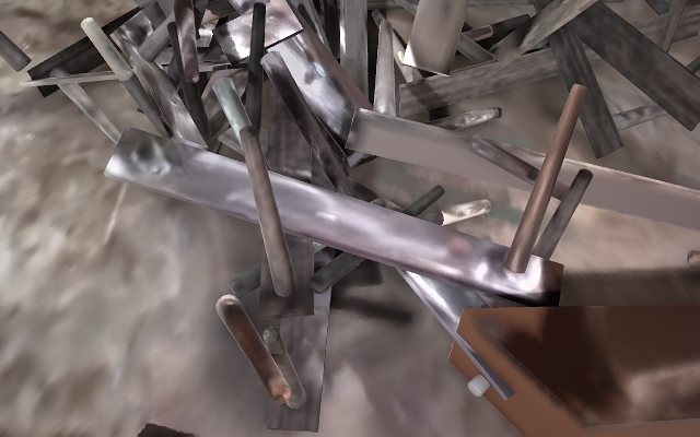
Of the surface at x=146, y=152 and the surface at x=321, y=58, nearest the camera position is the surface at x=146, y=152.
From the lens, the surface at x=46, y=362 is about 59.2 centimetres away.
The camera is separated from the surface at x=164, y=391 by 57.4 centimetres.
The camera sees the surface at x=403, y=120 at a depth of 55.1 centimetres.
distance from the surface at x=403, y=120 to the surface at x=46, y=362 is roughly 36.2 centimetres
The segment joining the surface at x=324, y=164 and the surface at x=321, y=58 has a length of 11.4 centimetres.
